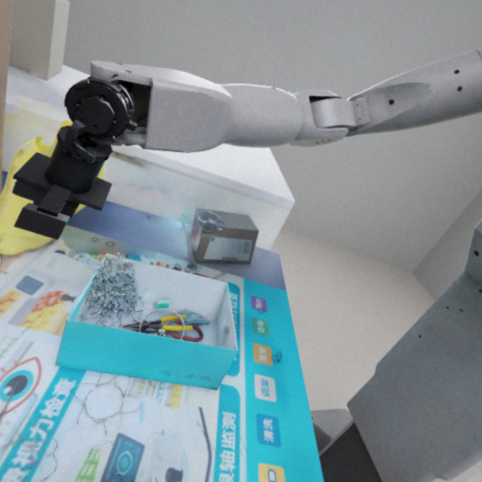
Q1. What is the width of the small box @ 230,243, in inches?
A1. 7.7 inches

Q2. Is the yellow handled needle nose pliers @ 153,324 nearer to the camera than the shiny grey blob @ 210,222, or the other way round?
A2. the yellow handled needle nose pliers

